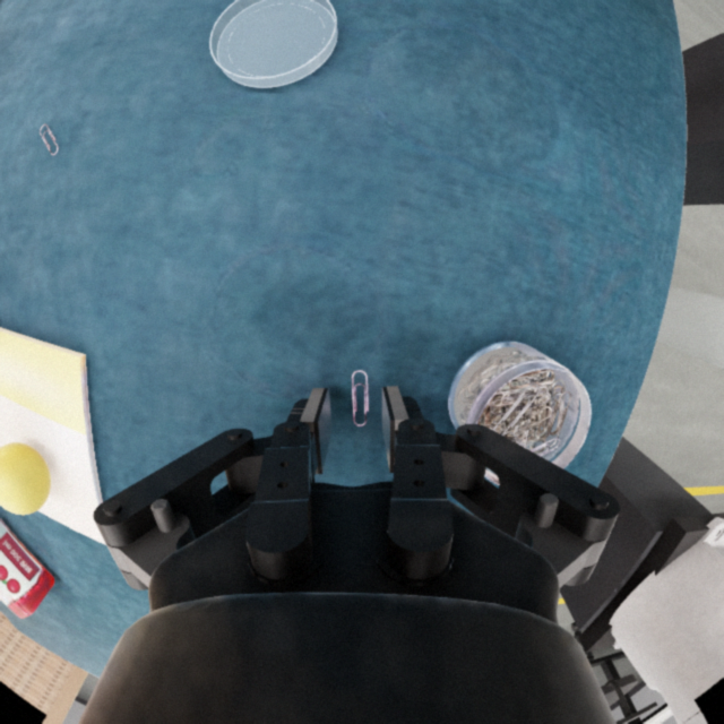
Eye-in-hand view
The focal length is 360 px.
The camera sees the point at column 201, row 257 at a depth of 0.152 m.
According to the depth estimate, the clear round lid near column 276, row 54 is 0.122 m from the camera.
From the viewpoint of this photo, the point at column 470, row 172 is 0.142 m away.
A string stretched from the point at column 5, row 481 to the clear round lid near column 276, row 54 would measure 0.278 m.
